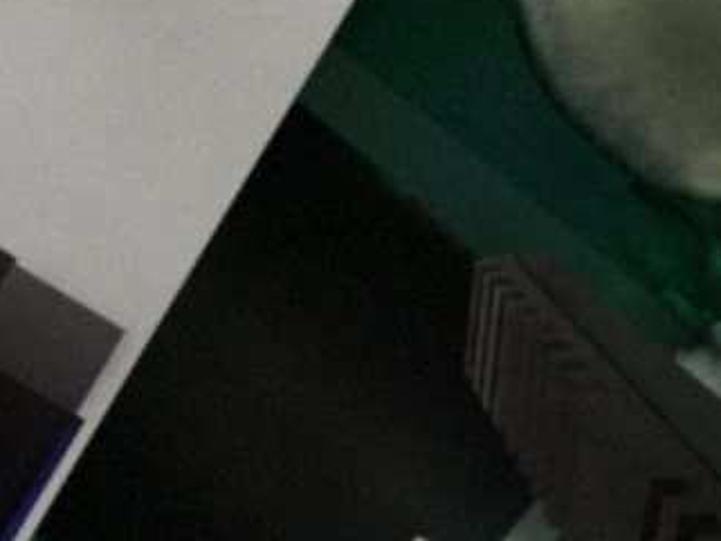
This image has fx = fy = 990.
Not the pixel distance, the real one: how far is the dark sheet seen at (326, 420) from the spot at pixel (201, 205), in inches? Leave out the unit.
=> 1.9
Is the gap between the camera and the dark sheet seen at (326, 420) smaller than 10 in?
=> Yes.
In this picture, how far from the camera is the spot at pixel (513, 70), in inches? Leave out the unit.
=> 7.7
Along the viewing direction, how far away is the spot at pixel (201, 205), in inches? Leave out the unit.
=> 7.4
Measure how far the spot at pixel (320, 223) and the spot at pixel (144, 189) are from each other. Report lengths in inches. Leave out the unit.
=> 1.3
